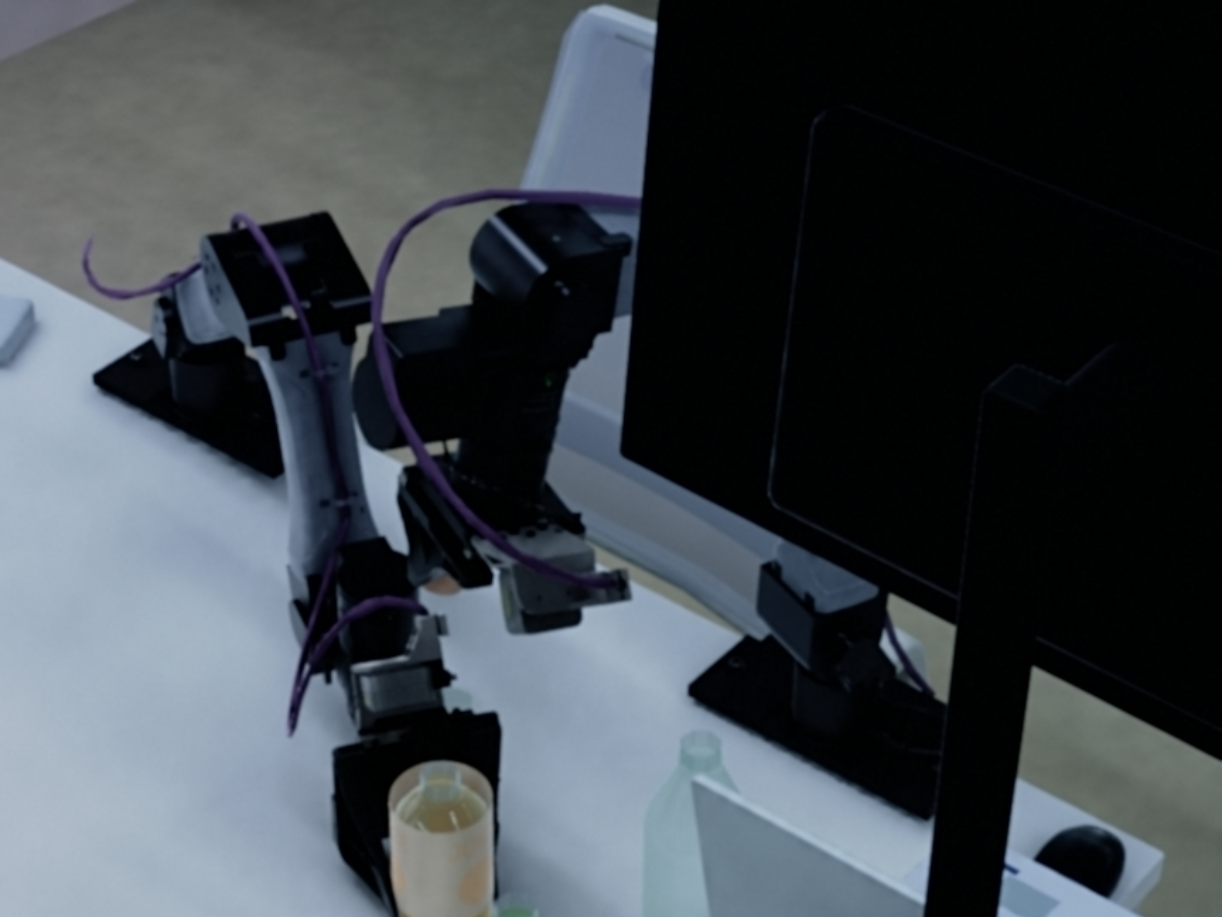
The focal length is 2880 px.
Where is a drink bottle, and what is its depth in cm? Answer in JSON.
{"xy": [440, 872], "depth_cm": 186.1}
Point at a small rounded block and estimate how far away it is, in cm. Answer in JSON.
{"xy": [4, 317], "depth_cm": 245.7}
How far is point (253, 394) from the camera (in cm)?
237.1
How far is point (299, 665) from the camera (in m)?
2.02
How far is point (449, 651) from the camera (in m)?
2.15
